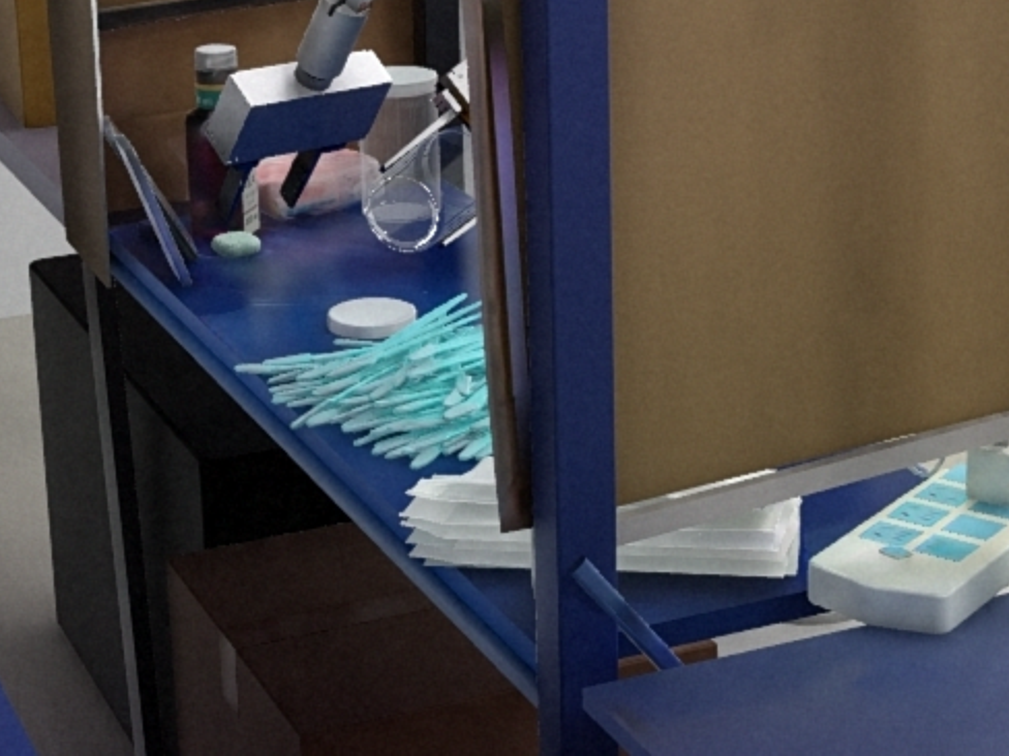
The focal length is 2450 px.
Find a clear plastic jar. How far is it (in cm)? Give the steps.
Pixel: (400, 211)
Endpoints: (404, 157), (456, 227)
Size in the image = √((456 − 404)² + (227 − 157)²) = 87 px
True size ≈ 8.1 cm
Depth = focal length × true size / size in the image = 2450 × 8.1 / 87 = 228.1 cm
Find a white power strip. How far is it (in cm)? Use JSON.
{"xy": [896, 564], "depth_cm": 164.1}
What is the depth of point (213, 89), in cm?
249.2
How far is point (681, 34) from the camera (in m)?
1.537
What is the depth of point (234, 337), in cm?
222.8
